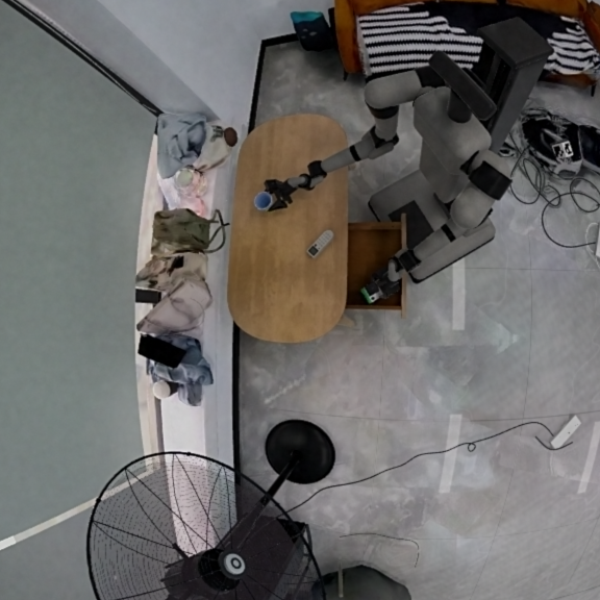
> distance the blue grey crumpled cloth seen at <174, 142> and the olive green bag seen at <193, 228>
Roughly is fine.
about 0.4 m
> distance the pale tote bag seen at <190, 303> and the surface at <494, 488>
Roughly is fine.
about 1.9 m
> distance the surface at <527, 466> and the surface at <541, 361>
Roughly is fine.
about 0.6 m
> distance the surface at <503, 40> and the surface at <353, 427>
Roughly is fine.
about 1.7 m
> distance the surface at <452, 14> and the surface at <384, 400>
Roughly is fine.
about 2.2 m
